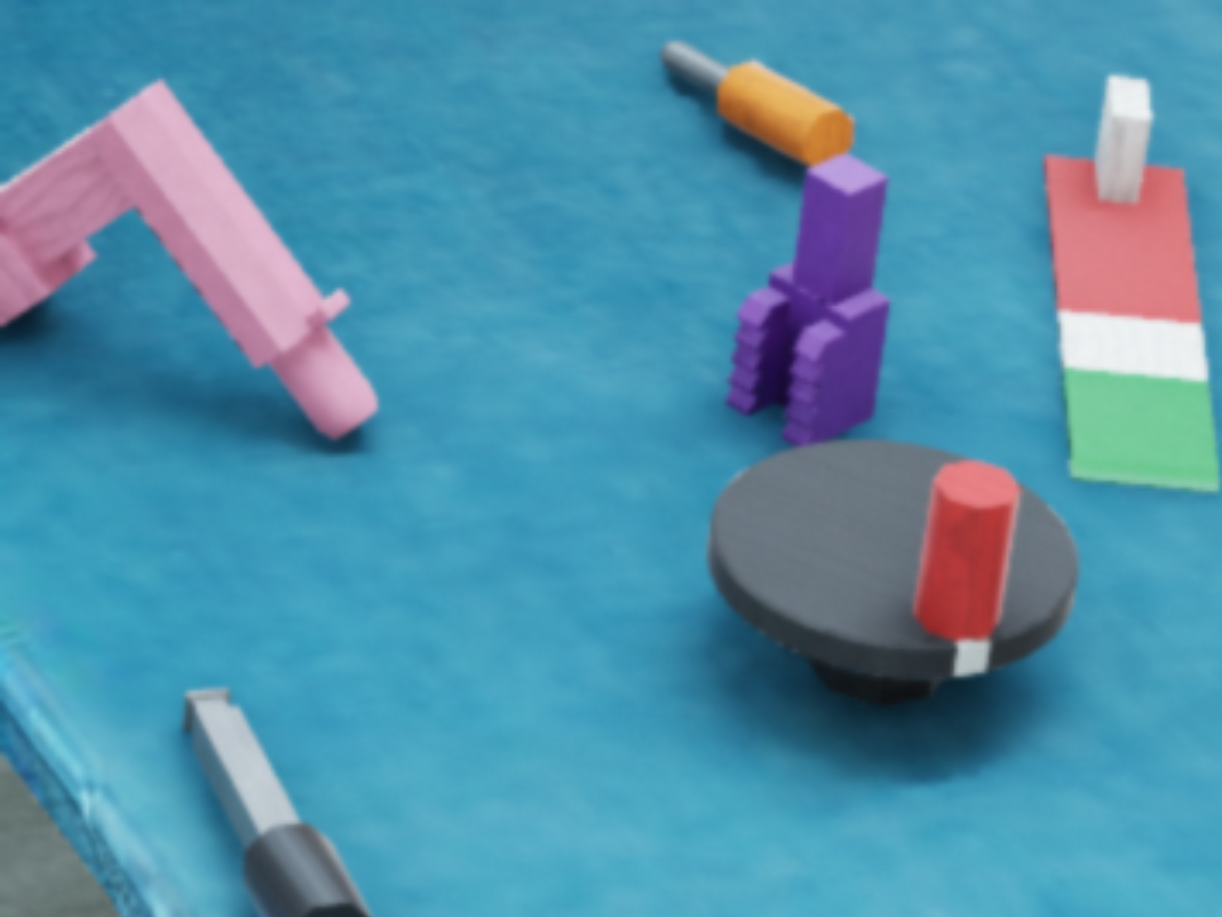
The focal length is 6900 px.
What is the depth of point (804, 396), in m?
1.641
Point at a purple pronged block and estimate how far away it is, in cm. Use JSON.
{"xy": [832, 389], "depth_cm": 164.5}
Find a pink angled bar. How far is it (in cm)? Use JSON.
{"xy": [224, 238], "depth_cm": 159.7}
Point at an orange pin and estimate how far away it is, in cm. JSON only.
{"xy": [750, 111], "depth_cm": 175.3}
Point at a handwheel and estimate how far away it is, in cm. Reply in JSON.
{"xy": [887, 578], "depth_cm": 154.7}
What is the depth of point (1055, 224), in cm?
174.7
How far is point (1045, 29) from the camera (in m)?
1.836
